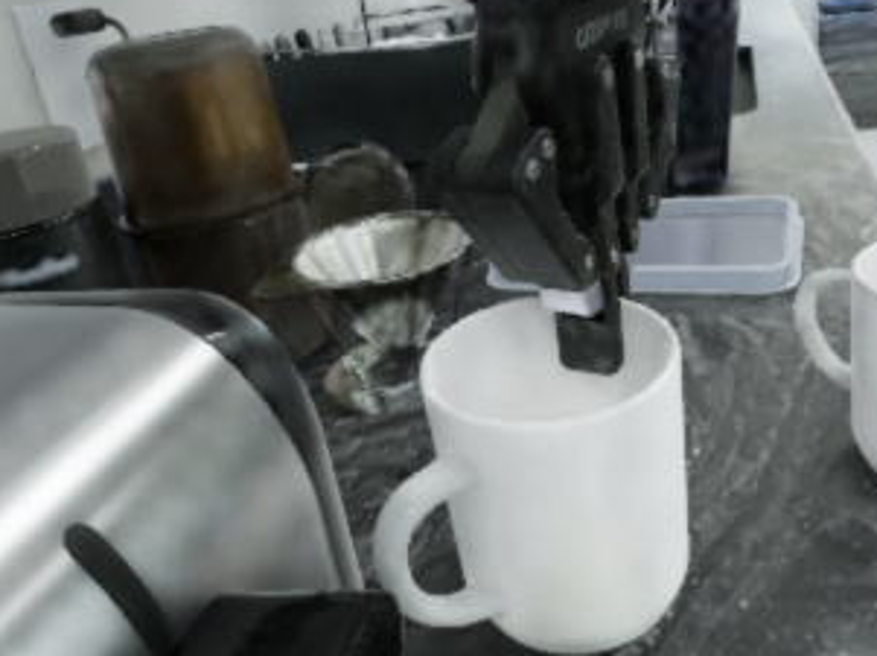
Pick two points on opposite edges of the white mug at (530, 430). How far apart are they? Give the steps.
True size ≈ 11.0 cm
Endpoints: (530, 297), (530, 646)
Apparent size = 646 − 297 = 349 px
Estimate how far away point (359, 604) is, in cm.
11.2
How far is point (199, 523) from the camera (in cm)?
12.1
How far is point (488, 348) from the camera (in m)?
0.283
